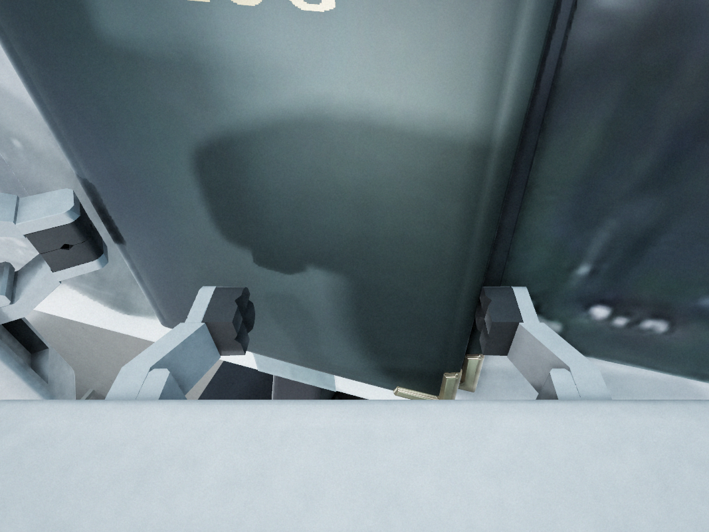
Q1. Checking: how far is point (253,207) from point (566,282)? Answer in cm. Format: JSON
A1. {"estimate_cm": 10.7}

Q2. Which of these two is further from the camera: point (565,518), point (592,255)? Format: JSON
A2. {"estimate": "point (592,255)"}

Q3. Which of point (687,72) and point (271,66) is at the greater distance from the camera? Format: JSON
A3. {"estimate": "point (271,66)"}

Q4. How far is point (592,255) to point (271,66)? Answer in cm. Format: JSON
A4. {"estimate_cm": 10.5}

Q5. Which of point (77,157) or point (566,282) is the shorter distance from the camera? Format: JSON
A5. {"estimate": "point (566,282)"}

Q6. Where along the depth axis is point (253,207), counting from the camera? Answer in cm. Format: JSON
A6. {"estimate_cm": 14.1}

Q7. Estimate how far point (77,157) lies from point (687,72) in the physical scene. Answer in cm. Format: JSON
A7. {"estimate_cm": 18.5}

